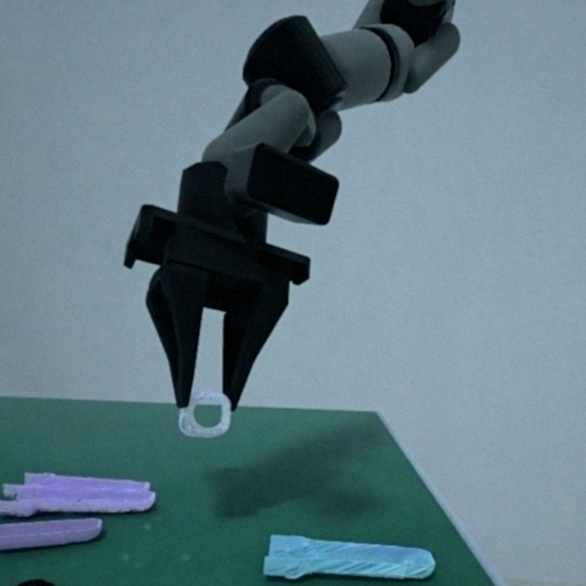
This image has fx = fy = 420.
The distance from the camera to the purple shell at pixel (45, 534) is 230 mm.
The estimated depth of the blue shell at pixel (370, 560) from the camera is 202 mm.
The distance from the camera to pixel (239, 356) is 261 mm.
